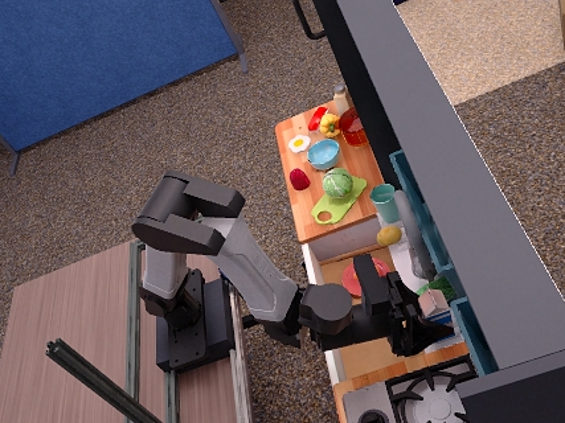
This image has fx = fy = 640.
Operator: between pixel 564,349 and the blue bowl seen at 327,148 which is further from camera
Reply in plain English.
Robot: The blue bowl seen at 327,148 is the farther one.
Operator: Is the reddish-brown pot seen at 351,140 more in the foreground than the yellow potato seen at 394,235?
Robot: no
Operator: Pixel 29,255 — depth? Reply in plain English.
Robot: It's 2.49 m away.
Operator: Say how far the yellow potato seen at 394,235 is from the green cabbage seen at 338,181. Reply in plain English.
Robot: roughly 0.17 m
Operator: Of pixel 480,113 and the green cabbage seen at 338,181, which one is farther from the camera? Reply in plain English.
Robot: It would be pixel 480,113.
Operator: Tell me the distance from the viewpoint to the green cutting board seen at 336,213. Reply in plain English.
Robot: Approximately 1.26 m.
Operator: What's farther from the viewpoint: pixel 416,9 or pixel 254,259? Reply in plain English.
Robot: My answer is pixel 416,9.
